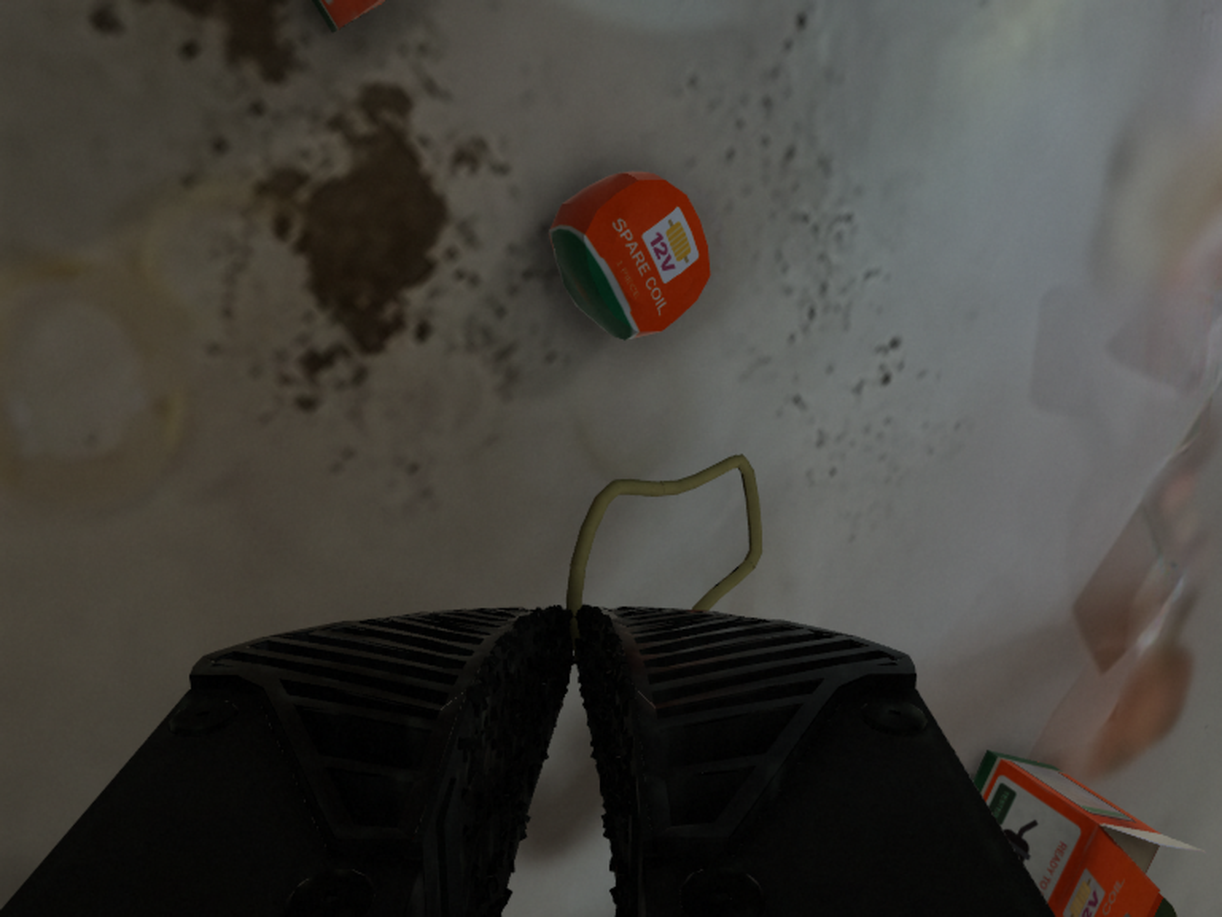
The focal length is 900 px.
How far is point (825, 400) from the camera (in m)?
0.267
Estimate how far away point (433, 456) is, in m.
0.215
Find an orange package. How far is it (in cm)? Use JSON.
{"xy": [626, 280], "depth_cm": 19.6}
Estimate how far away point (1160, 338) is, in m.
0.334
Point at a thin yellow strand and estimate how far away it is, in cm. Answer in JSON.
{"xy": [589, 534], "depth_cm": 11.9}
